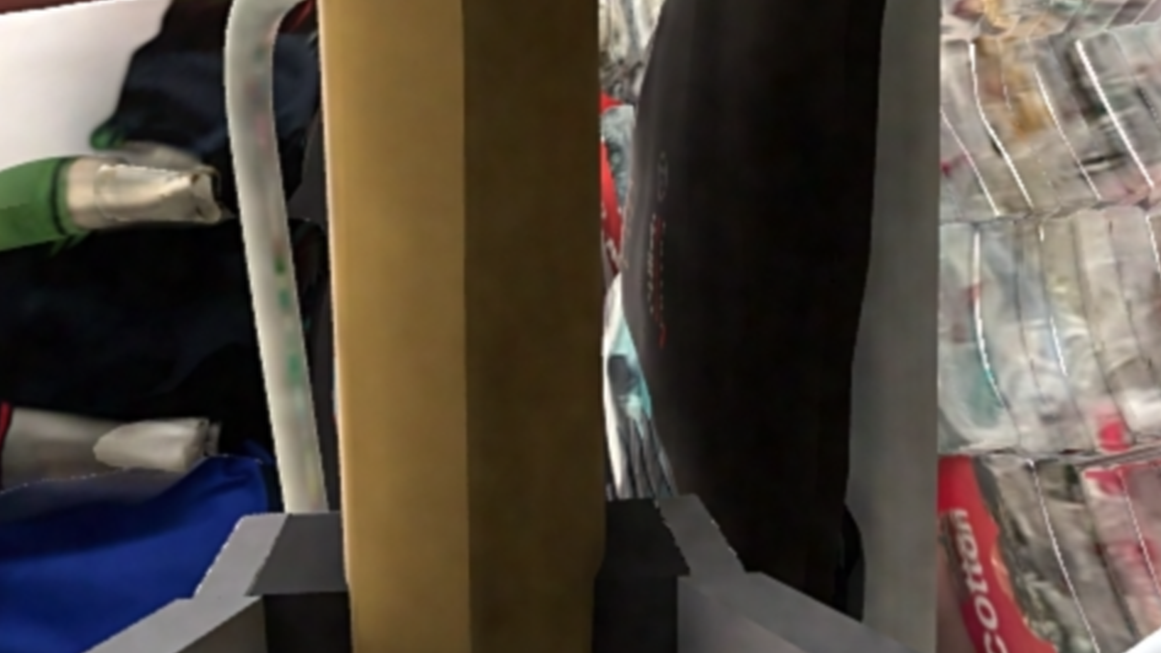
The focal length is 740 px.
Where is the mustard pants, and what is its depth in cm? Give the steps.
Pixel: (487, 344)
Endpoints: (324, 118), (601, 108)
Span in the image = √((601 − 324)² + (118 − 108)²) = 277 px
Actual span ≈ 2.2 cm
Distance = focal length × actual span ÷ span in the image = 740 × 2.2 ÷ 277 = 5.9 cm
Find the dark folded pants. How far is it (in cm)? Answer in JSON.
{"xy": [786, 136], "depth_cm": 16.8}
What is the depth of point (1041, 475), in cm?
70.7
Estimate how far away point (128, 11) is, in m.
1.167
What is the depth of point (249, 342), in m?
0.888
